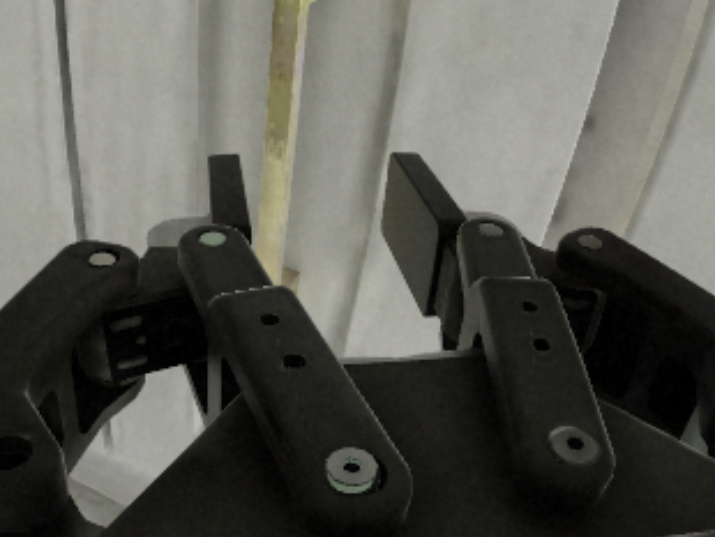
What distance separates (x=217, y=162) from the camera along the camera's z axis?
15.4cm

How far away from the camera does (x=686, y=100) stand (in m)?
0.183

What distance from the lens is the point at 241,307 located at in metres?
0.097

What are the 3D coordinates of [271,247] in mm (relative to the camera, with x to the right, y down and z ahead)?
(-29, -7, 243)

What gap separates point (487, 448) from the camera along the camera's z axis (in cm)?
8.8

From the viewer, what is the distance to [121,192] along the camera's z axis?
0.925 feet

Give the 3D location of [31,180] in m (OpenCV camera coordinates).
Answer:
(-0.143, -0.037, 0.299)

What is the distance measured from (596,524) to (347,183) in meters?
0.183

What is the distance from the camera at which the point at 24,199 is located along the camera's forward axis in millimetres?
308

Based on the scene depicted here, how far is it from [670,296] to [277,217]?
0.142 metres

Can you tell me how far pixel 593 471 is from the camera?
7.7cm

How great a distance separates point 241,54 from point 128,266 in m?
0.137

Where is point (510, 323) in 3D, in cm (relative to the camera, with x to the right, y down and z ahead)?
(2.1, 0.8, 10.0)

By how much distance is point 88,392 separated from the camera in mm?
117

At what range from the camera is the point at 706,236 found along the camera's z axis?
0.205 meters
